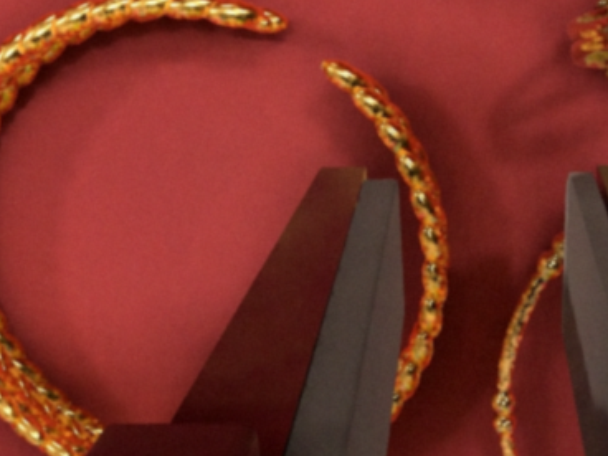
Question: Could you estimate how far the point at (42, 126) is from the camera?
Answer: About 10.7 centimetres.

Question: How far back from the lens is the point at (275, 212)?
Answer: About 10.4 centimetres.

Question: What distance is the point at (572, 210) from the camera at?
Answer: About 7.0 centimetres.

